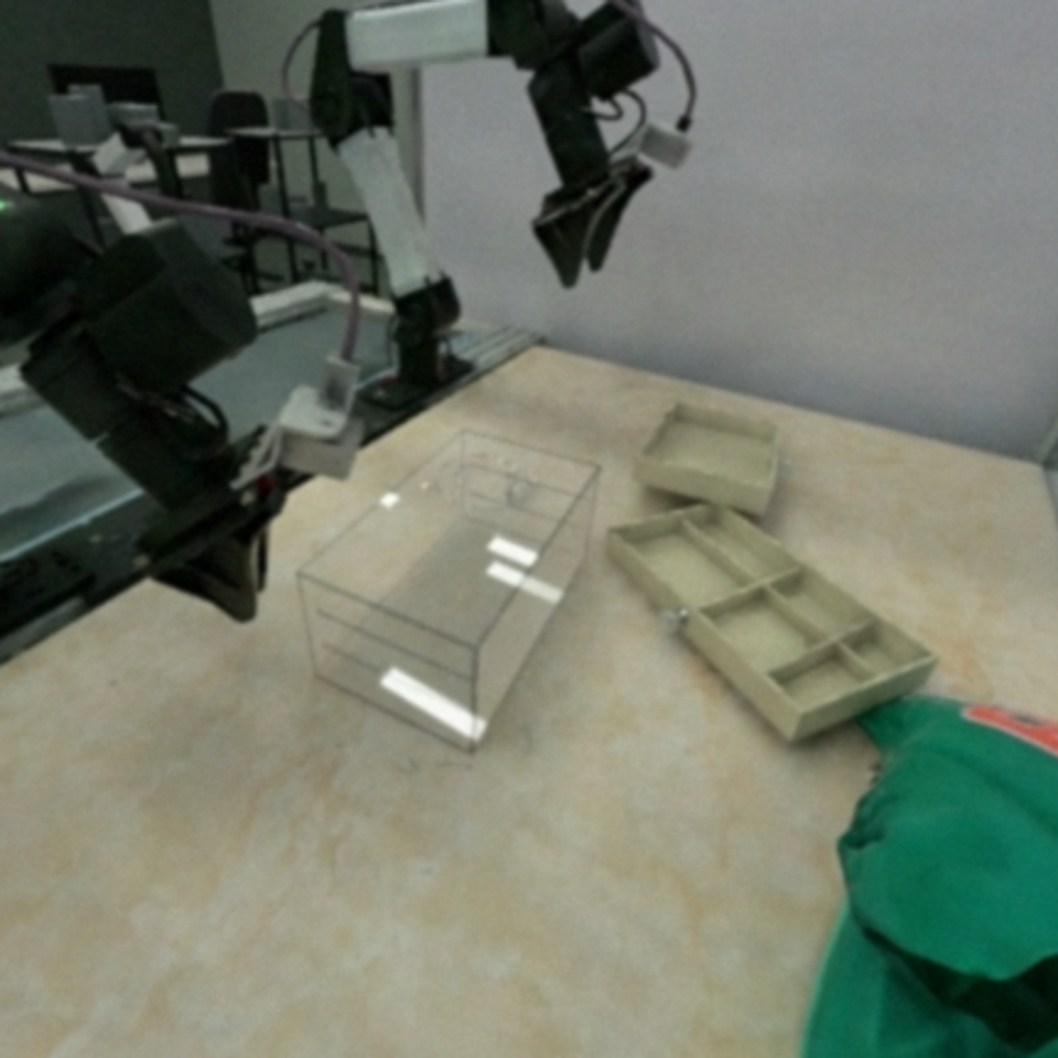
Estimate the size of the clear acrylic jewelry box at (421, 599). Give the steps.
True size ~ 25.0 cm
Endpoints: (363, 701), (511, 442)
Apparent size = sqrt((511 - 363)**2 + (701 - 442)**2) = 298 px
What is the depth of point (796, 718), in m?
0.391
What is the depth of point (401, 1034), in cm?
28.4
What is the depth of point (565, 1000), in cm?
29.6
